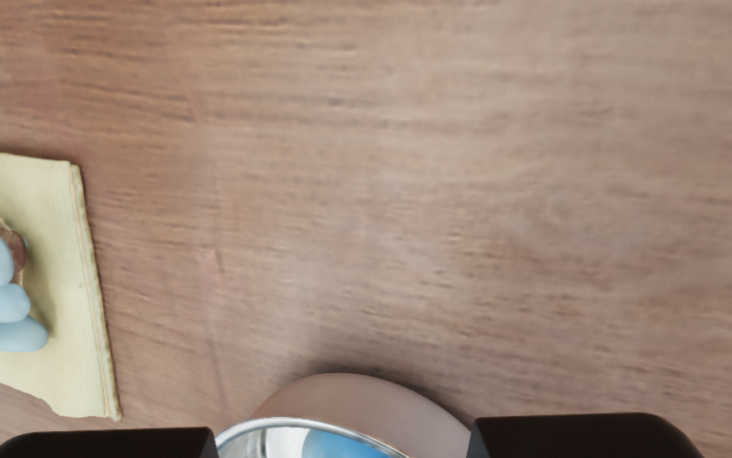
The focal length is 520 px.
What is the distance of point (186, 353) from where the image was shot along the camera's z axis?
0.18m

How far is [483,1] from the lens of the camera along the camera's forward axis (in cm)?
10.8

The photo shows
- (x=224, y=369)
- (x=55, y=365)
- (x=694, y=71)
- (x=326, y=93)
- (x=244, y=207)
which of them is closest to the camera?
(x=694, y=71)

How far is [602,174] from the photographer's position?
11.1 cm

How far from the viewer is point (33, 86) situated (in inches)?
6.31

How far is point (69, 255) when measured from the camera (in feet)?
0.57

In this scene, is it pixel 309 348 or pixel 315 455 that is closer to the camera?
pixel 315 455

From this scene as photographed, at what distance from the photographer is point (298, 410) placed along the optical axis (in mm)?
137

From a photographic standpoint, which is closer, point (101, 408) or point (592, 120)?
point (592, 120)

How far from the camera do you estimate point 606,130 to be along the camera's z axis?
0.11 meters

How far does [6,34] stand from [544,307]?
0.17m

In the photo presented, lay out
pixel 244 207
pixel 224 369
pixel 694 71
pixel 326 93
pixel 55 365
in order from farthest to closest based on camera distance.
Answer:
pixel 55 365, pixel 224 369, pixel 244 207, pixel 326 93, pixel 694 71

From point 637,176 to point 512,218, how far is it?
0.03 meters

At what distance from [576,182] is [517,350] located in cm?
4.6

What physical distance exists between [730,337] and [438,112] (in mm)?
81

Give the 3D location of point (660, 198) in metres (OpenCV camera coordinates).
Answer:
(0.062, -0.006, 0.109)

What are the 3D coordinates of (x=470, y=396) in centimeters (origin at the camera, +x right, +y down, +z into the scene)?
(2.9, 4.6, 14.3)

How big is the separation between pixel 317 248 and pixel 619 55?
0.09m

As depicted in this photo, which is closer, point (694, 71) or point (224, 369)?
point (694, 71)

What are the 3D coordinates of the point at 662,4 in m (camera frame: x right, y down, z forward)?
(0.056, -0.042, 0.097)

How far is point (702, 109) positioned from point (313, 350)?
0.381 feet

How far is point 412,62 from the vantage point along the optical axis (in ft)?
0.38

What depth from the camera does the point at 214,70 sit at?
0.14m
